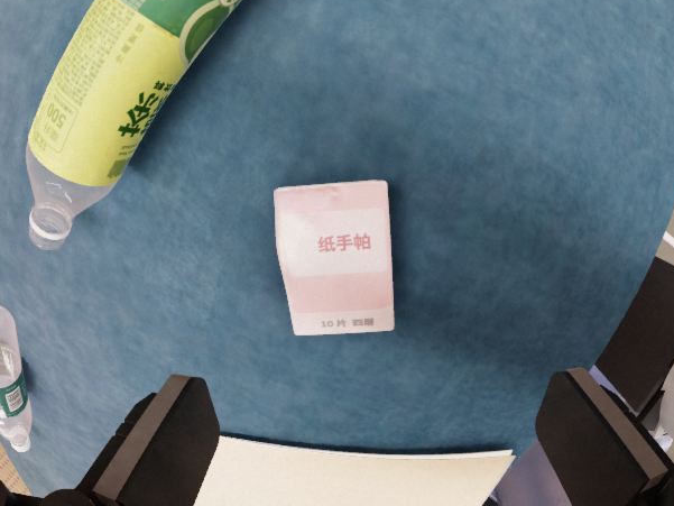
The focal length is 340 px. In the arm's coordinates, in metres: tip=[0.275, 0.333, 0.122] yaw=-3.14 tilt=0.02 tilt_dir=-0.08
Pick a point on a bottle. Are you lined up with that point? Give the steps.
Bottle: pixel (148, 60)
Where the gripper would land: (373, 269)
Offset right in the picture ≈ -0.094 m
Offset up in the picture ≈ 0.098 m
Picture right, in the arm's axes = (cos(yaw), sin(yaw)) = (cos(-3.14), sin(-3.14)) = (-1.000, -0.002)
Picture up, in the arm's axes = (-sin(yaw), cos(yaw)) = (0.002, -1.000)
Move = offset right * picture right + offset up * picture up = -0.094 * (-1.000, -0.002) + 0.098 * (0.002, -1.000) = (0.094, -0.098) m
New position = tip + move = (0.275, 0.333) + (0.094, -0.098) = (0.369, 0.235) m
Distance to move = sqrt(0.094^2 + (-0.098)^2) = 0.136 m
Lined up (within 0.02 m)? 0.136 >= 0.02, so no
